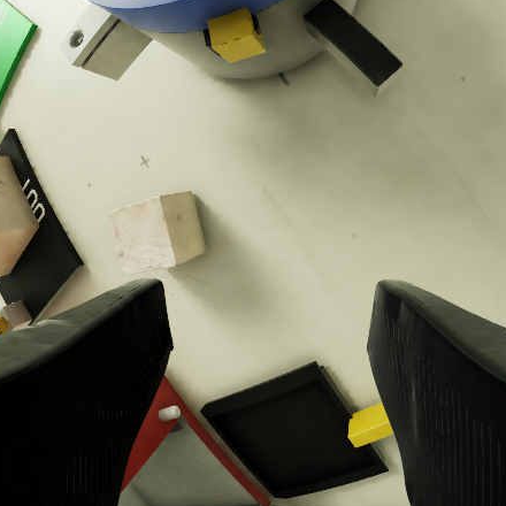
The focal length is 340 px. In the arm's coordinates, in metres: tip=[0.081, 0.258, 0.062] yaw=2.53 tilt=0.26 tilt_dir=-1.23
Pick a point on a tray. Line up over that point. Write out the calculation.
Tray: pixel (306, 430)
Spot straight below the gripper: (317, 240)
Error right in the picture ≈ -0.002 m
Error up in the picture ≈ -0.138 m
Picture right, in the arm's axes = (cos(yaw), sin(yaw)) = (cos(2.53), sin(2.53)) = (-0.819, 0.574)
Picture up, in the arm's axes = (-sin(yaw), cos(yaw)) = (-0.574, -0.819)
Move = error right · picture right + error up · picture up = -0.002 · (-0.819, 0.574) + (-0.138) · (-0.574, -0.819) = (0.081, 0.112) m
New position = tip + move = (0.081, 0.258) + (0.081, 0.112) = (0.162, 0.370) m
Distance to move = √(0.081² + 0.112²) = 0.138 m
Lined up before moving (within 0.02 m)? 0.138 ≥ 0.02, so no
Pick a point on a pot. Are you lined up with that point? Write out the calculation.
Pot: pixel (315, 28)
Spot straight below the gripper: (317, 240)
Error right in the picture ≈ 0.006 m
Error up in the picture ≈ 0.103 m
Picture right, in the arm's axes = (cos(yaw), sin(yaw)) = (cos(2.53), sin(2.53)) = (-0.819, 0.574)
Picture up, in the arm's axes = (-sin(yaw), cos(yaw)) = (-0.574, -0.819)
Move = error right · picture right + error up · picture up = 0.006 · (-0.819, 0.574) + 0.103 · (-0.574, -0.819) = (-0.064, -0.081) m
New position = tip + move = (0.081, 0.258) + (-0.064, -0.081) = (0.017, 0.177) m
Distance to move = √((-0.064)² + (-0.081)²) = 0.103 m
Lined up (within 0.02 m)? 0.103 ≥ 0.02, so no
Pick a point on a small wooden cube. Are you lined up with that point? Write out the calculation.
Small wooden cube: pixel (155, 223)
Spot straight below the gripper: (317, 240)
Error right in the picture ≈ -0.080 m
Error up in the picture ≈ 0.013 m
Picture right, in the arm's axes = (cos(yaw), sin(yaw)) = (cos(2.53), sin(2.53)) = (-0.819, 0.574)
Picture up, in the arm's axes = (-sin(yaw), cos(yaw)) = (-0.574, -0.819)
Move = error right · picture right + error up · picture up = -0.080 · (-0.819, 0.574) + 0.013 · (-0.574, -0.819) = (0.058, -0.057) m
New position = tip + move = (0.081, 0.258) + (0.058, -0.057) = (0.139, 0.201) m
Distance to move = √(0.058² + (-0.057)²) = 0.081 m
Lined up (within 0.02 m)? 0.081 ≥ 0.02, so no
